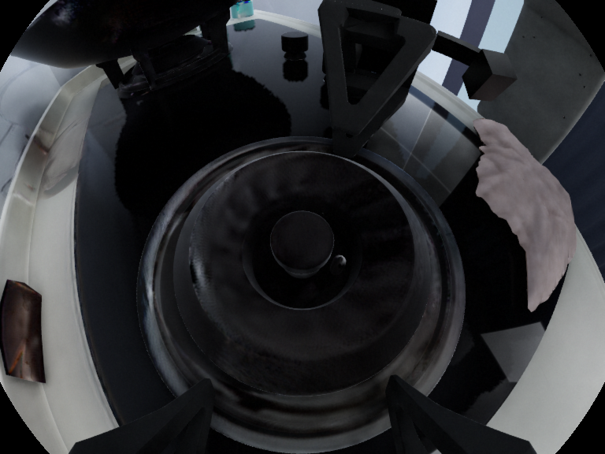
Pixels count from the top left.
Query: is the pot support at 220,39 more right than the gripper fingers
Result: no
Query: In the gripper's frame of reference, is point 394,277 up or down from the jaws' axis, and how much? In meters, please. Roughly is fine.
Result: Move 0.06 meters up.
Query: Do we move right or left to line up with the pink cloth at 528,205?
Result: The pink cloth at 528,205? right.
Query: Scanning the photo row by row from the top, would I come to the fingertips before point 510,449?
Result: Yes.
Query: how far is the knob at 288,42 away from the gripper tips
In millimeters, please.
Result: About 349 millimeters.
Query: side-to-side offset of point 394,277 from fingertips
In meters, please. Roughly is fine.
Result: 0.04 meters right, roughly.
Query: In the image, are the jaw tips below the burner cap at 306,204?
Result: Yes.
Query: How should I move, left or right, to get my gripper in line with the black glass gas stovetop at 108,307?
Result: Looks like left.
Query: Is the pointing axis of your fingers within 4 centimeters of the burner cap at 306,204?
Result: no
